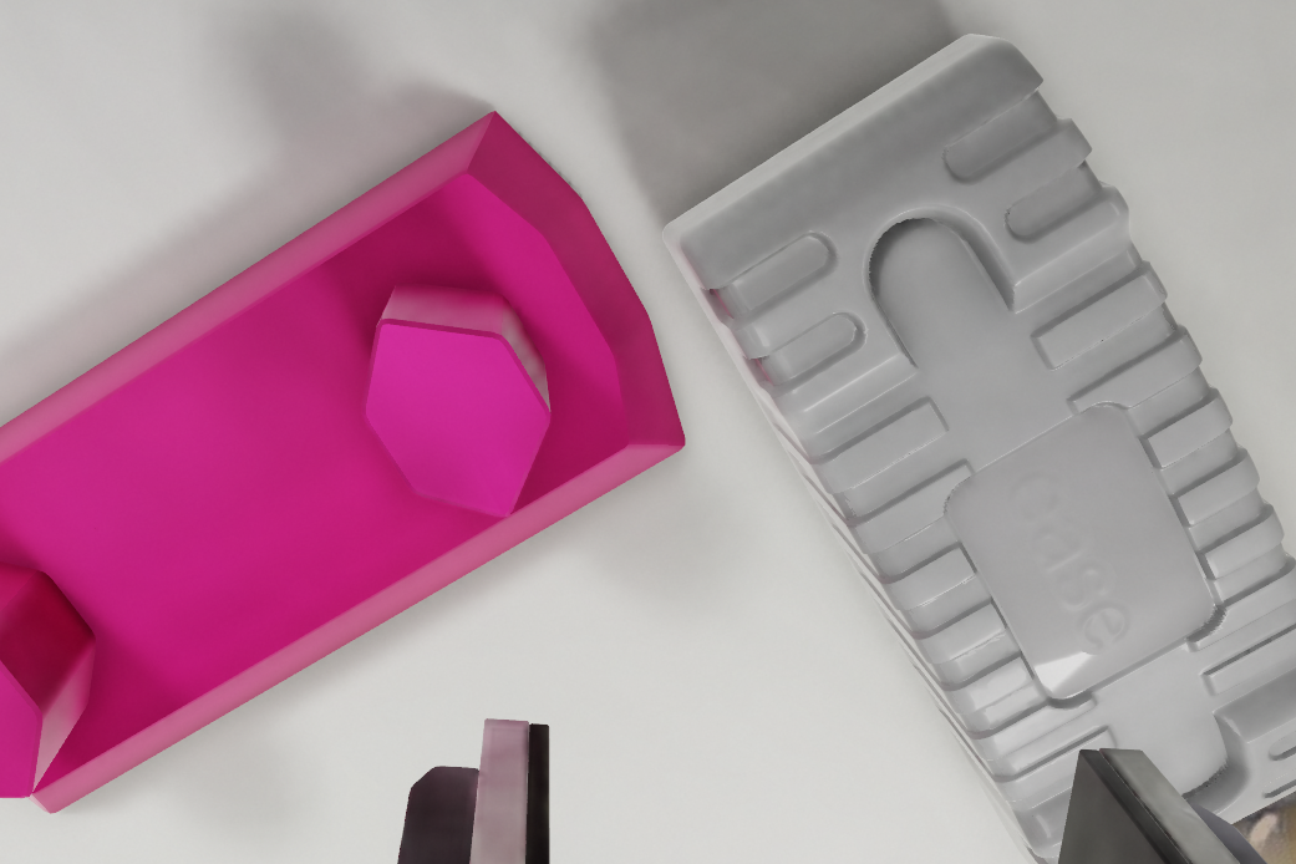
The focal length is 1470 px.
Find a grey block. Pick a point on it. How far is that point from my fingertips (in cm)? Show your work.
Where the fingertips would meet: at (797, 791), depth ~ 17.1 cm
Grey block: at (1027, 357), depth ~ 21.2 cm
Forward = object depth - fingertip depth = 21.2 - 17.1 = 4.1 cm
Right of the fingertips ~ 4.0 cm
Down from the fingertips ~ -5.8 cm
Straight-line distance = sqrt(forward**2 + right**2 + down**2) = sqrt(4.1**2 + 4.0**2 + (-5.8)**2) = 8.2 cm
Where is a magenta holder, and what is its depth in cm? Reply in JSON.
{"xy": [440, 362], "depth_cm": 20.9}
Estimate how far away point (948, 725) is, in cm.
26.6
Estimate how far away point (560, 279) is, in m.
0.239
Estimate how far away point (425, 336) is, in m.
0.207
